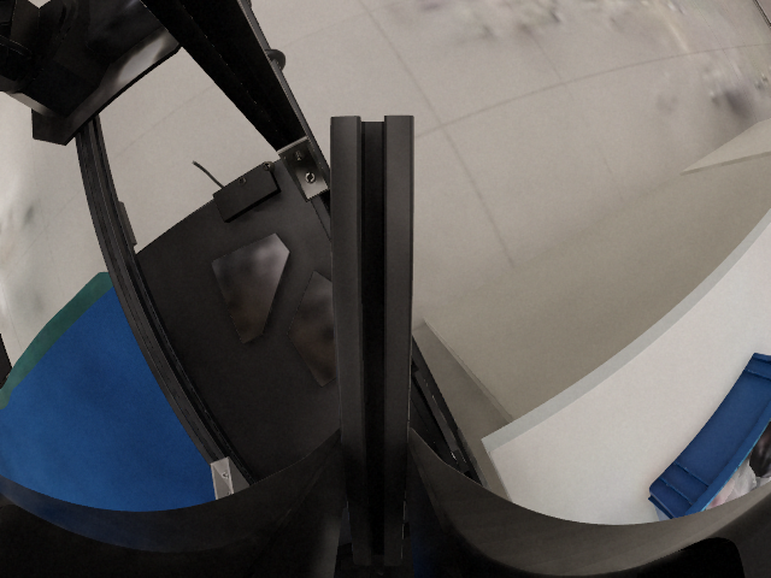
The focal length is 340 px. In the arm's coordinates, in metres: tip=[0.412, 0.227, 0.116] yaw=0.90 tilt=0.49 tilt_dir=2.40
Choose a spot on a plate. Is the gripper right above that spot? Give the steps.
Plate: at (248, 275)
Where the gripper would land: (373, 348)
Error right in the image ≈ -0.086 m
Error up in the image ≈ 0.053 m
Image right, in the arm's axes = (cos(yaw), sin(yaw)) = (cos(0.90), sin(0.90)) = (0.622, 0.783)
Image up, in the arm's axes = (-sin(yaw), cos(yaw)) = (-0.783, 0.622)
Move = error right * image right + error up * image up = -0.086 * (0.622, 0.783) + 0.053 * (-0.783, 0.622) = (-0.095, -0.034) m
Target = tip + move = (0.412, 0.227) + (-0.095, -0.034) = (0.317, 0.193) m
Distance to move = sqrt((-0.095)^2 + (-0.034)^2) = 0.101 m
Lined up (within 0.02 m)? 0.101 >= 0.02, so no
